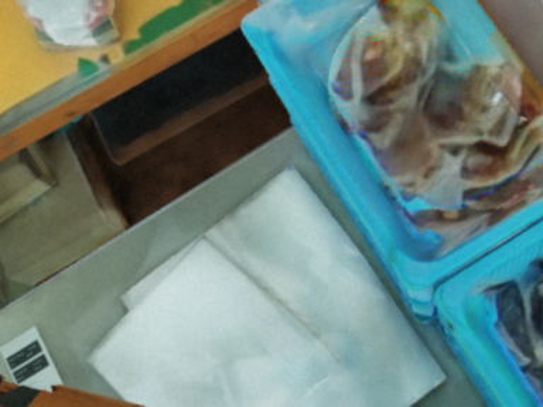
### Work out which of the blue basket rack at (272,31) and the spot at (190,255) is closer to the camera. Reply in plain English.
The nearer to the camera, of the blue basket rack at (272,31) and the spot at (190,255), is the blue basket rack at (272,31).

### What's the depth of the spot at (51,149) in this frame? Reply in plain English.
The distance between the camera and the spot at (51,149) comes out to 193.2 cm.

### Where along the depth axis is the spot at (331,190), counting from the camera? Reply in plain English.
Seen from the camera, the spot at (331,190) lies at a depth of 110.4 cm.

